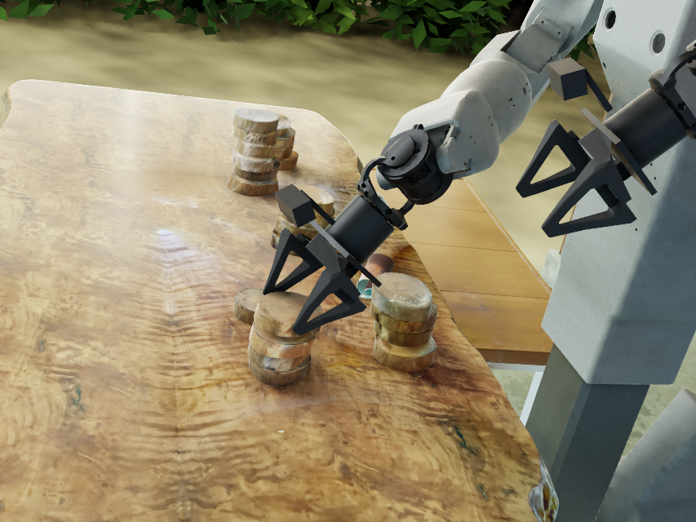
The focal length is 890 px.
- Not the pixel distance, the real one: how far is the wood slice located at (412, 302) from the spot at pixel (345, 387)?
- 13 cm
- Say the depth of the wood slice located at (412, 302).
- 105 cm
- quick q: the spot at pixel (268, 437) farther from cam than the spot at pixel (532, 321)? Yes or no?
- No
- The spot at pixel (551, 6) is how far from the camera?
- 132 cm
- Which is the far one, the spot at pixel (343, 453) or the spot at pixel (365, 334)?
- The spot at pixel (365, 334)
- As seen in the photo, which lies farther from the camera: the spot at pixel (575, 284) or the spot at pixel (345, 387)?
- The spot at pixel (575, 284)
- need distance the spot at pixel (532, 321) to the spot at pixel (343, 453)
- 111 cm
